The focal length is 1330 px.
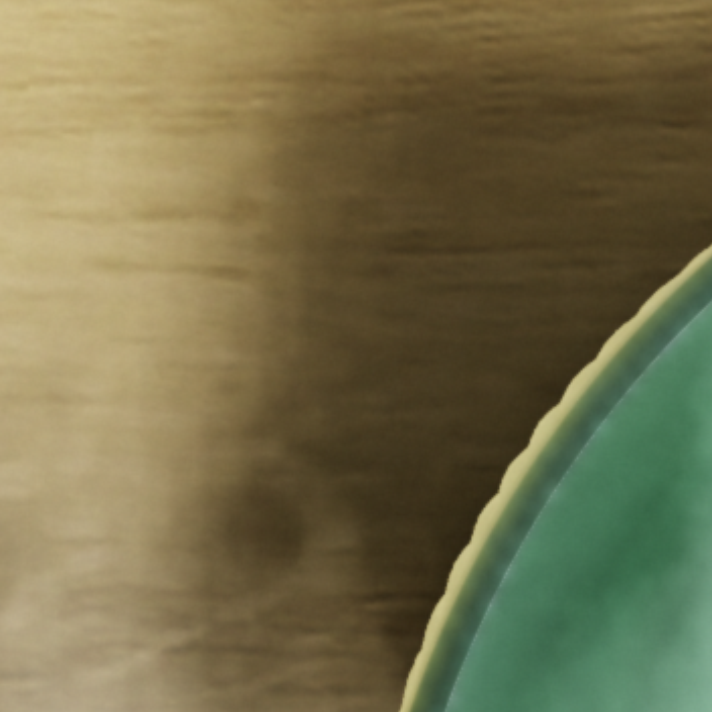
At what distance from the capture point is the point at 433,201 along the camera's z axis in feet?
0.530

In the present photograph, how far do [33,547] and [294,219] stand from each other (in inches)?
1.93

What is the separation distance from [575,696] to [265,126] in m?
0.076

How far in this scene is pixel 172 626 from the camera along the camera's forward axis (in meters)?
0.158

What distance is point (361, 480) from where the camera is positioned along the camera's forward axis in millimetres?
160

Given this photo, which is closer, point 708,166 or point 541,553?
point 541,553

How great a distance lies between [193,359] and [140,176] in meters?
0.022

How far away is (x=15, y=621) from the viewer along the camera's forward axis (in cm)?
15.6

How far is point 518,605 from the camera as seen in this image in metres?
0.136

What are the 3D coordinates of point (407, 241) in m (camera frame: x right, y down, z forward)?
(0.006, -0.014, 0.161)

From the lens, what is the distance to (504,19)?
163 millimetres

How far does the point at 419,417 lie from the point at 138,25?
58 mm

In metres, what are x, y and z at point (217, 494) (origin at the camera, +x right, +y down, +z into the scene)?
(-0.016, 0.016, 0.159)

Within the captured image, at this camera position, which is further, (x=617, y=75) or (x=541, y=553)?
(x=617, y=75)

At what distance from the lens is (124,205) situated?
0.158 metres

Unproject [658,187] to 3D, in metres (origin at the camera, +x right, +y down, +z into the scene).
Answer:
(0.038, -0.021, 0.164)

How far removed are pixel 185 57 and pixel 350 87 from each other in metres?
0.020

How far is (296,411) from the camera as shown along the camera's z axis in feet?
0.524

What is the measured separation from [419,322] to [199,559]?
38 millimetres

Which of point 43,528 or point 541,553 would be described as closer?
point 541,553

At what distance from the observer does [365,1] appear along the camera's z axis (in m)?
0.161
